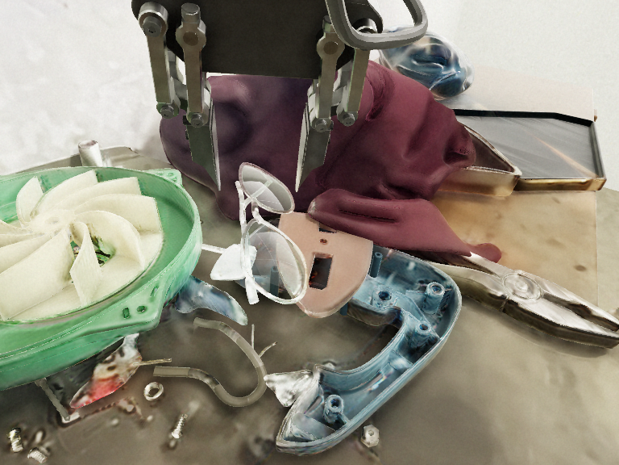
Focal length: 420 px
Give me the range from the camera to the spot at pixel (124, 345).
25.4 centimetres
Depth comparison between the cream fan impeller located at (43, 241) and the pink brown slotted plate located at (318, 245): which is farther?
The pink brown slotted plate
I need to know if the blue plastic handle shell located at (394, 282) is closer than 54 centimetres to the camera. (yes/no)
Yes
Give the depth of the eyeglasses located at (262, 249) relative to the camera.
26.2 centimetres
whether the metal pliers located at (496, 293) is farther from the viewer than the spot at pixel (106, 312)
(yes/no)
Yes
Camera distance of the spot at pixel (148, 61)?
43.3 centimetres
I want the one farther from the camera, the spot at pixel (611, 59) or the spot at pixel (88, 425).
The spot at pixel (611, 59)
